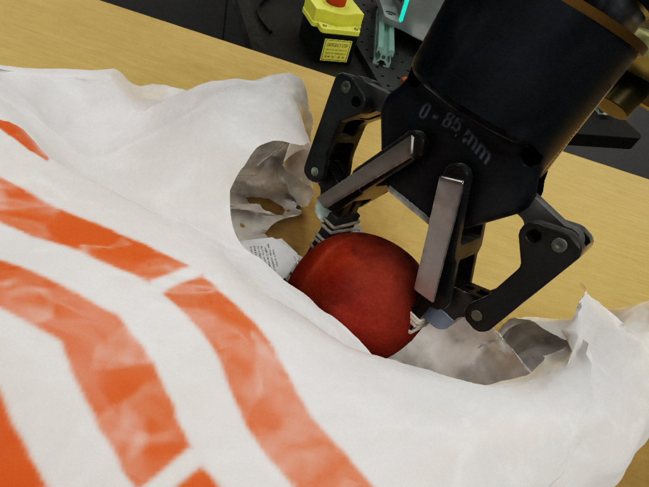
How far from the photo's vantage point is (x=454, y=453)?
0.121 m

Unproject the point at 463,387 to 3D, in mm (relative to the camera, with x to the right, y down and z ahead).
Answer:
(42, 43, 141)

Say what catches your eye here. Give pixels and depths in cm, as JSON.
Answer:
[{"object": "stop button", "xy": [339, 18], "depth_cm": 63.9}]

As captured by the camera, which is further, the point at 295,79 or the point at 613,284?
the point at 613,284

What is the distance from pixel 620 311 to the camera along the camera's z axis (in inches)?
10.21

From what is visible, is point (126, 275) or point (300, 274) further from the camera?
point (300, 274)

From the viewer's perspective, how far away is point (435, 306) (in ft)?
0.729

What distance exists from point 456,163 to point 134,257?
13.4 centimetres

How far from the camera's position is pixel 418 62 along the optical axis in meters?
0.193

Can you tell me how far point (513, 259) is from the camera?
400 mm

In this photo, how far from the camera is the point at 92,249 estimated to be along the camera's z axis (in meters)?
0.143

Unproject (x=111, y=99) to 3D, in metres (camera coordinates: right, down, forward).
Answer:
(-0.128, -0.086, 0.283)

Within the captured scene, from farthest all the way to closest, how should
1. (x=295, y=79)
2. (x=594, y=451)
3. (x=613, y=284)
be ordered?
(x=613, y=284) → (x=295, y=79) → (x=594, y=451)

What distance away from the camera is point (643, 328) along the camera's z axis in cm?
22.0

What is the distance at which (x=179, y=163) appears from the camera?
22.1 cm

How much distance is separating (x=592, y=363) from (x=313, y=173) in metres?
0.157

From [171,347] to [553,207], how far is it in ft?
1.472

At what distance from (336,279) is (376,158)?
2.39 inches
